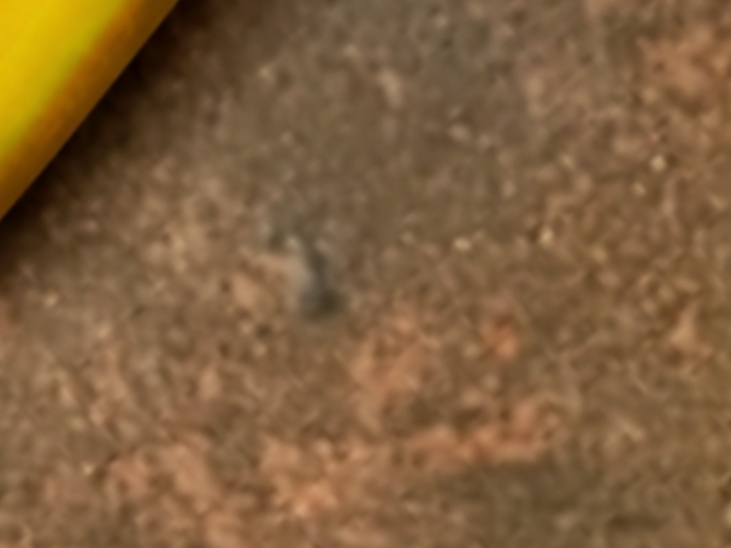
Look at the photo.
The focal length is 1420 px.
Question: depth from camera for the spot at (630, 215)
[A] 0.416 meters [B] 0.260 meters
Answer: [B] 0.260 meters

Question: Judging from the image, how far is the spot at (47, 330) from the spot at (258, 326)?
[A] 0.021 meters [B] 0.071 meters [C] 0.038 meters
Answer: [C] 0.038 meters

Question: Is the gap between the camera and the spot at (517, 278) smaller than 0.14 meters?
[A] Yes [B] No
Answer: [B] No

